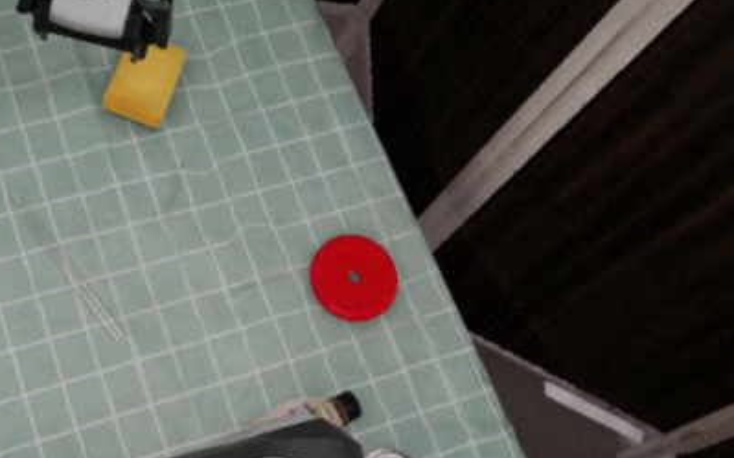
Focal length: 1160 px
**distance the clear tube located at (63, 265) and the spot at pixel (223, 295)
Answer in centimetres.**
Best guess: 17 cm.

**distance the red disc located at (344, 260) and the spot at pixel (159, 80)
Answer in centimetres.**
Best guess: 29 cm.

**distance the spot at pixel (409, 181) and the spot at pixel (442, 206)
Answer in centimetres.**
Best guess: 17 cm.

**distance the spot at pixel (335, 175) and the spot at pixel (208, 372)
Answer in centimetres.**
Best guess: 27 cm.

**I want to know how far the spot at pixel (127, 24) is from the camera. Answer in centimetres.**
About 98 cm from the camera.

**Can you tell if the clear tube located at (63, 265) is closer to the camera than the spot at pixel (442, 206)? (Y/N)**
Y

